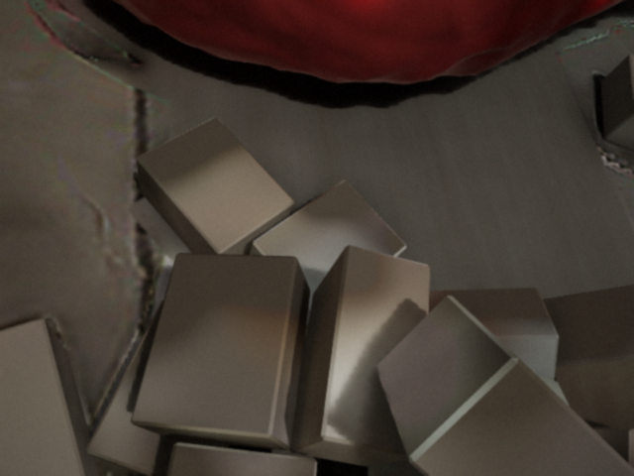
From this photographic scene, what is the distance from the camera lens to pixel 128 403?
0.354 ft

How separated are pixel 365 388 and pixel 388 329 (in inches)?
0.46

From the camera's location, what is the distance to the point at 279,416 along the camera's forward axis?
9.3 centimetres

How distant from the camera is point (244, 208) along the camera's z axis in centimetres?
13.6

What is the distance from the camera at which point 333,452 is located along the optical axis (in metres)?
0.093

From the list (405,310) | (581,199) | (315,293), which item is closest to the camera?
(405,310)

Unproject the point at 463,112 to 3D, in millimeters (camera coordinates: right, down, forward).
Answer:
(58, -50, 200)

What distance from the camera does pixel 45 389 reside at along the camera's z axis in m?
0.097

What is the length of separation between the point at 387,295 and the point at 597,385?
0.052m

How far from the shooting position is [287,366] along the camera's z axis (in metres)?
0.098

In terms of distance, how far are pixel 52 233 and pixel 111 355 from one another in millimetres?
38

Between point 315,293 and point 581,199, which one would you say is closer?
point 315,293

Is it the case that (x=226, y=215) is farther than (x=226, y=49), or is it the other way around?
(x=226, y=49)

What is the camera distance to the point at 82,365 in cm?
12.5

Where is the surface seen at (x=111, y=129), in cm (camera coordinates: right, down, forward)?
(-6.4, -3.4, 15.7)

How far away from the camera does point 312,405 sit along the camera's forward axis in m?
0.091

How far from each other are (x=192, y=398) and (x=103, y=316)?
0.169ft

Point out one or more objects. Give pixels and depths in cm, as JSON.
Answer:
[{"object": "block", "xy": [234, 319], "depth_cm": 9.9}]
